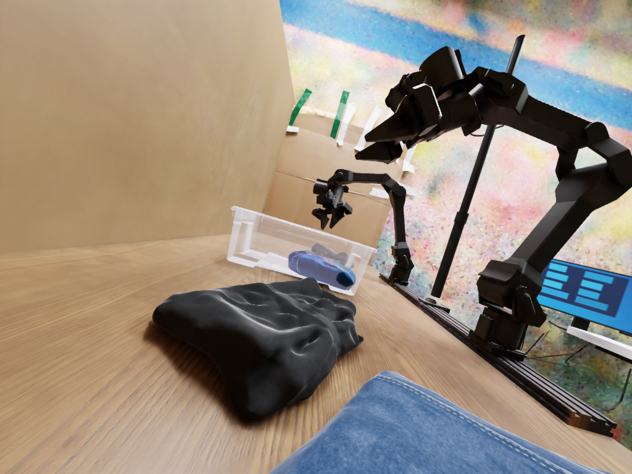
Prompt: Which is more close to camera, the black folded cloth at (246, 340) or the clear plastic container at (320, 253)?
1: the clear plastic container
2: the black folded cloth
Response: 2

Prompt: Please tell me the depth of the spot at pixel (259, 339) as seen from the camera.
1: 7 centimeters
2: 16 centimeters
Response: 2

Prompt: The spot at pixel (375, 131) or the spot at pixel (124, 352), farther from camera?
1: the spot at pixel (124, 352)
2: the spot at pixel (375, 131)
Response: 2

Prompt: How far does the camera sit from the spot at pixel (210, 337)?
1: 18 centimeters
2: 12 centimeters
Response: 1

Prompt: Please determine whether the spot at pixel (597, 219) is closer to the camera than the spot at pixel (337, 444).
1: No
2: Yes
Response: 1

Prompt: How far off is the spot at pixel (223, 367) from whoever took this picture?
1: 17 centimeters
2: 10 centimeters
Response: 1

